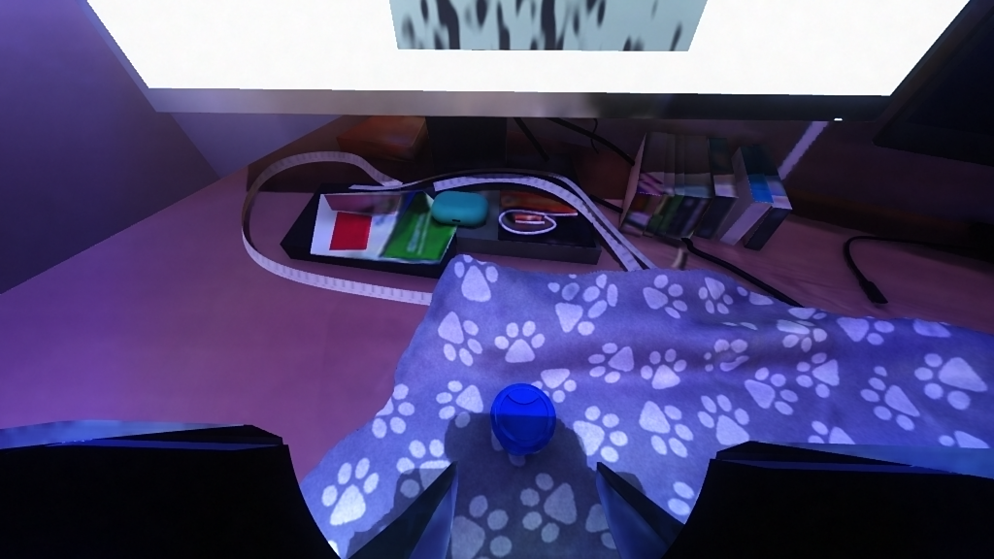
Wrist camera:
Operator: Check whether the width of the small blue container is under 60 mm.
Robot: yes
Operator: What's the camera's distance to the small blue container?
Robot: 167 mm
